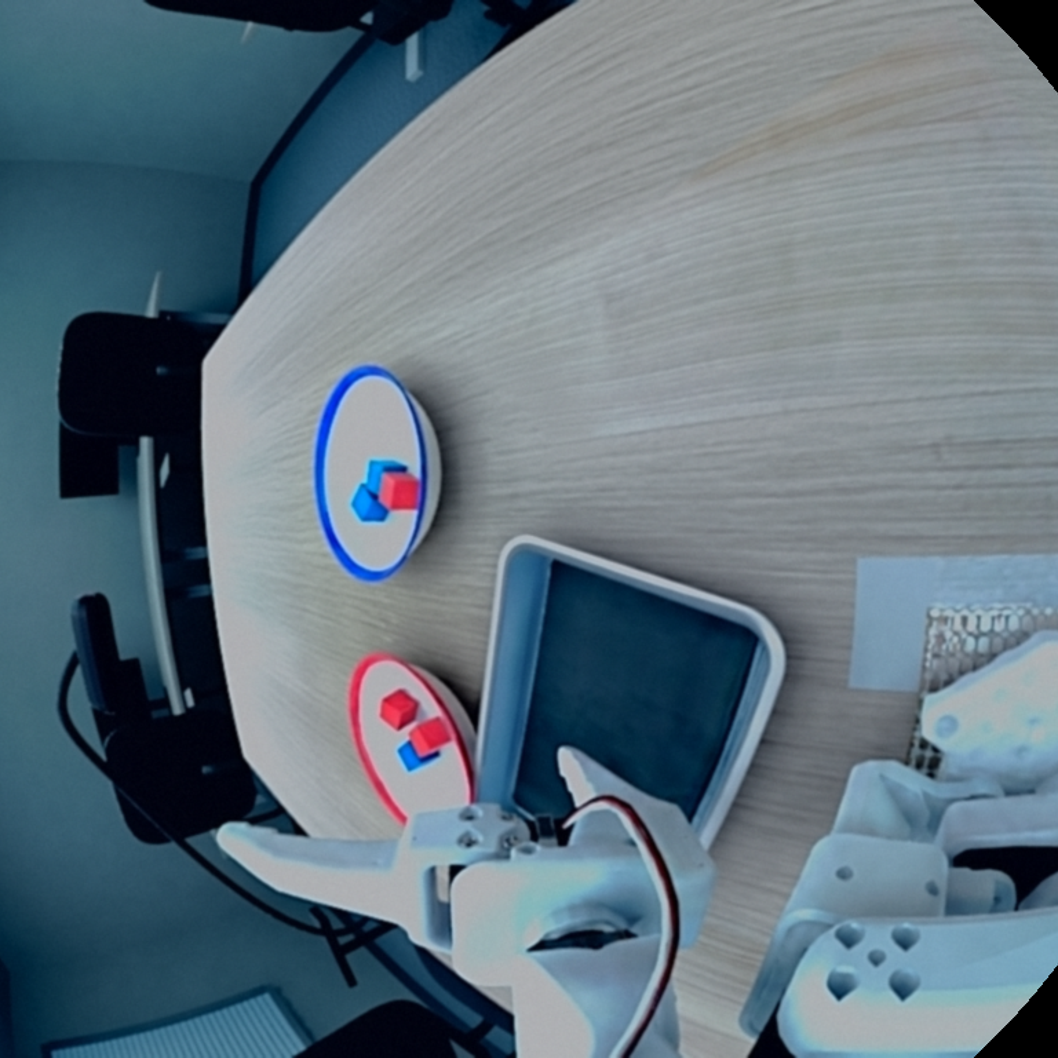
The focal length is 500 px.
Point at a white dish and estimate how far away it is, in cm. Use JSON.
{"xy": [357, 436], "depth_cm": 35.6}
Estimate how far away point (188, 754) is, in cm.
148.6
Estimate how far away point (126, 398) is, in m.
1.316
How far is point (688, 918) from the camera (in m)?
0.090
